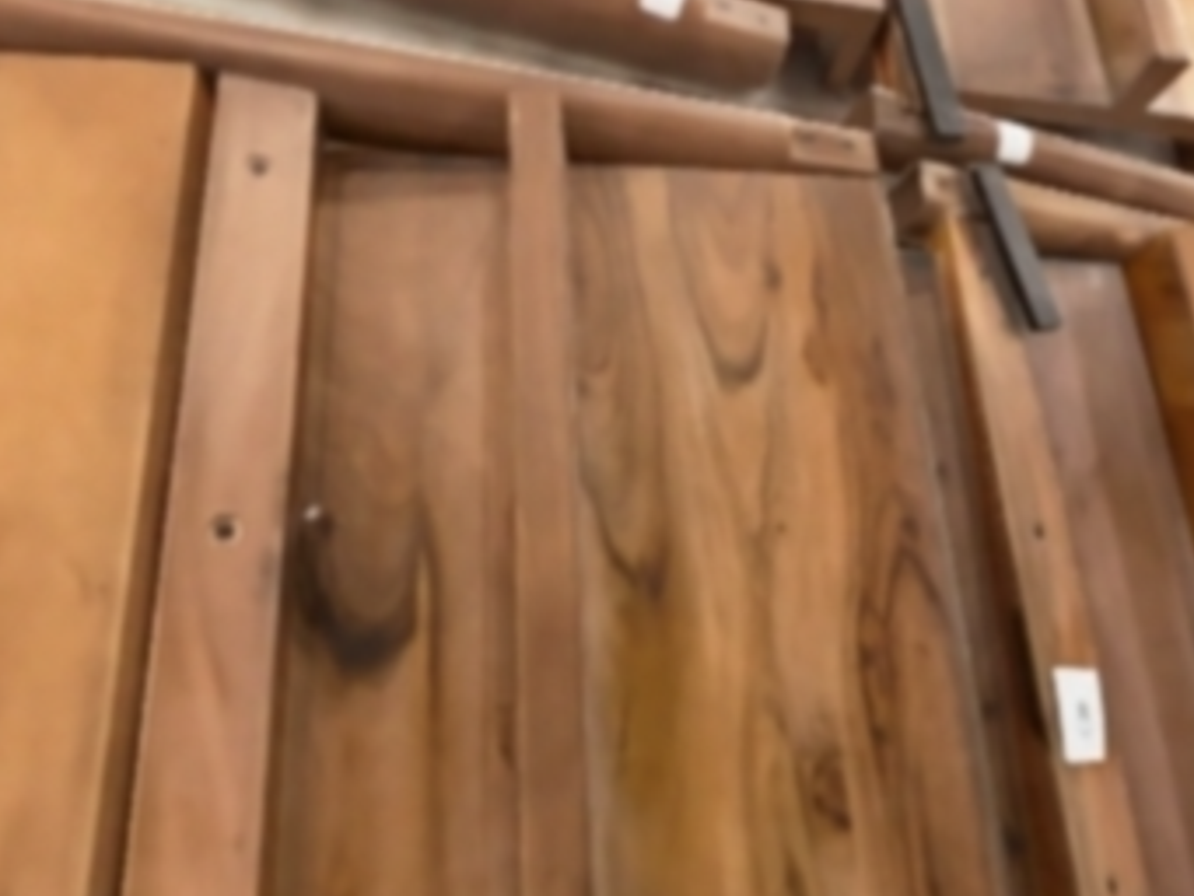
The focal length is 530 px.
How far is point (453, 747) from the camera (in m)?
0.199
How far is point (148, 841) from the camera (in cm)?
16.0
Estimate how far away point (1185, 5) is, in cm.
39.8
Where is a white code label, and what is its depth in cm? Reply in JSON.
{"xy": [1083, 733], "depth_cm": 24.4}
